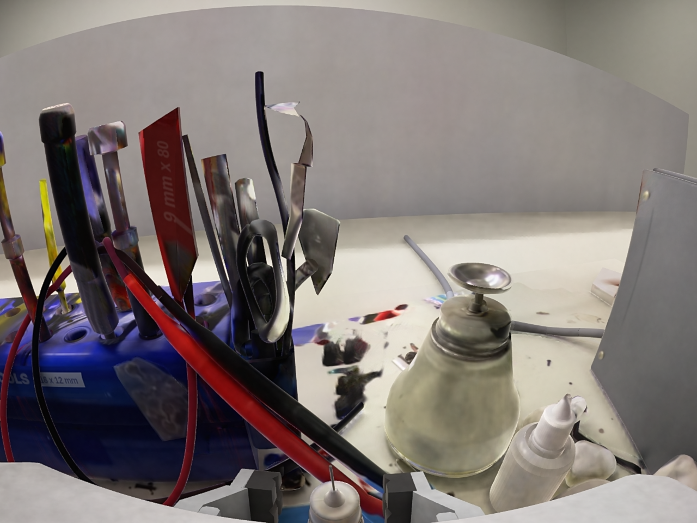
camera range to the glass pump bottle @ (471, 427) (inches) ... 6
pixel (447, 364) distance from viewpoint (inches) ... 6
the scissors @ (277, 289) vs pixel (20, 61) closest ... scissors @ (277, 289)
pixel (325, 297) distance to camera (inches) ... 15
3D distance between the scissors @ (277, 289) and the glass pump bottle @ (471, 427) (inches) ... 5
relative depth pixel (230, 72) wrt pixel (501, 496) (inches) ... 16
